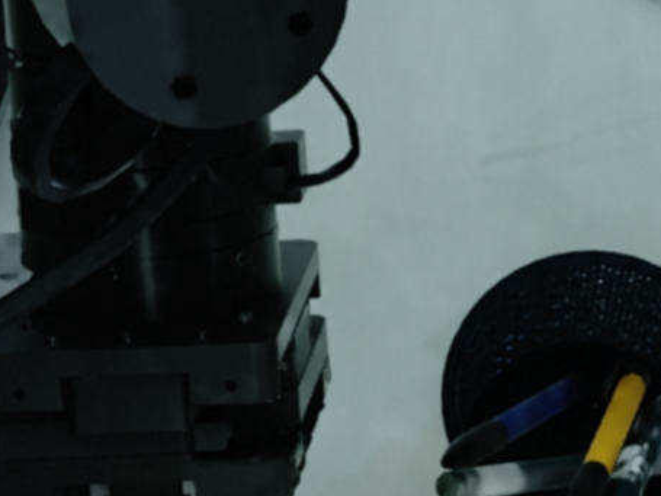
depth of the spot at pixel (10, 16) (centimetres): 90
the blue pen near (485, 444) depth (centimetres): 120
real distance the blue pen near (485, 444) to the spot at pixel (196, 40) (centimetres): 40
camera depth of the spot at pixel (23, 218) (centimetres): 91
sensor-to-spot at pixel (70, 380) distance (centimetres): 88
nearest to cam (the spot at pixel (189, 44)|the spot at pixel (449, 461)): spot at pixel (189, 44)
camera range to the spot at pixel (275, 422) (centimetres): 90
